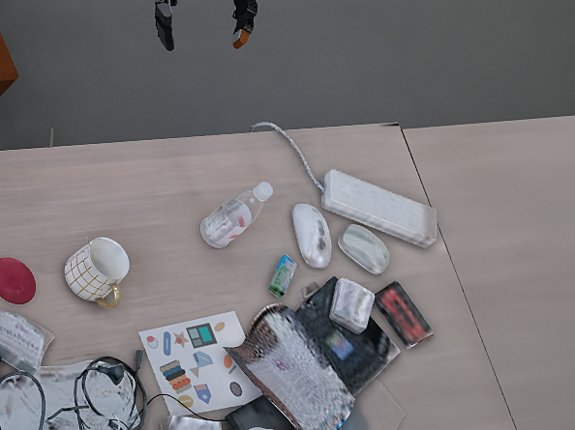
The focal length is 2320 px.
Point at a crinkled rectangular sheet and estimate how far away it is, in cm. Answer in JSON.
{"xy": [270, 342], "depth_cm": 413.5}
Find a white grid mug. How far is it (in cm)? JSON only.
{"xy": [107, 262], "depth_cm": 399.9}
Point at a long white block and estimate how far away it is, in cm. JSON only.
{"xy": [352, 199], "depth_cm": 441.8}
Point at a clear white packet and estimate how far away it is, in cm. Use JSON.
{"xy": [32, 344], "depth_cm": 382.1}
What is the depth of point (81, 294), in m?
3.944
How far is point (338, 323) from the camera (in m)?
4.250
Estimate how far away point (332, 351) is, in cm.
420.7
